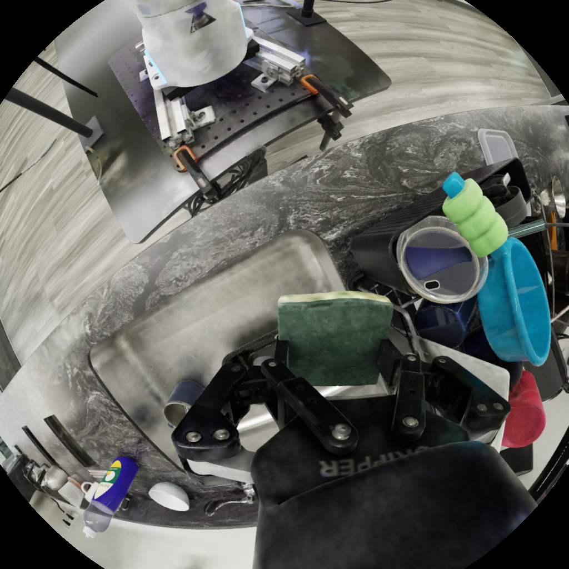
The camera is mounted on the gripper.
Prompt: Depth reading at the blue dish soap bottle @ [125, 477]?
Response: 330 mm.

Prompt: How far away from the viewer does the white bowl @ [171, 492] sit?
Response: 373 mm.

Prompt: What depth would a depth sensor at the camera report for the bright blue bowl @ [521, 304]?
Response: 159 mm.

